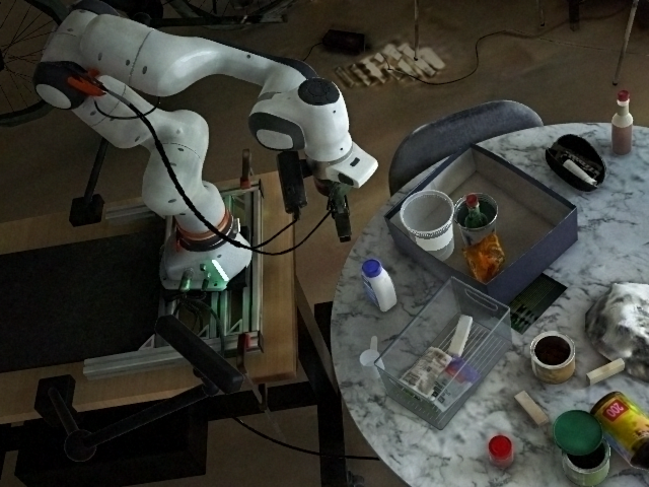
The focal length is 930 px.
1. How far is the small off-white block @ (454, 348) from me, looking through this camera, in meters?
1.90
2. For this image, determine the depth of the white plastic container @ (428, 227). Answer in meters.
2.11
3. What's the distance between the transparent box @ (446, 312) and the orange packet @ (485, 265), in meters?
0.13
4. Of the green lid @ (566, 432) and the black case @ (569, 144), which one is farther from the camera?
black case
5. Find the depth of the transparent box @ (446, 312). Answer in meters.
1.94
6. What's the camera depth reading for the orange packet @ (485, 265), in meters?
1.96
